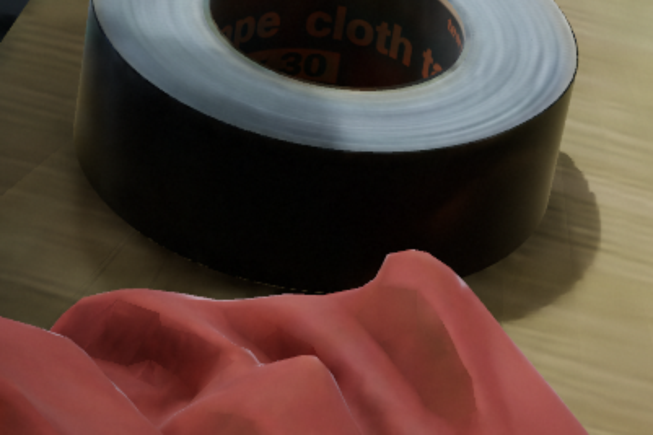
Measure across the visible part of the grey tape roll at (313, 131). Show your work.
Physical span ~ 14.2 cm
Edges: (81, 61), (563, 129)
Span in pixels = sqrt((563 - 81)**2 + (129 - 61)**2) = 487 px
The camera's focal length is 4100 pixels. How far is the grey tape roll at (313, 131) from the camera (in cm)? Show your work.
Distance from the camera = focal length * physical span / span in pixels = 4100 * 14.2 / 487 = 119.5 cm
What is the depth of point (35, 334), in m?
1.021
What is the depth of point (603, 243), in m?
1.233
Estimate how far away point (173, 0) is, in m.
1.213
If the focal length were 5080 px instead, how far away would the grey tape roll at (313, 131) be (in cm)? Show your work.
Distance from the camera = focal length * physical span / span in pixels = 5080 * 14.2 / 487 = 148.1 cm
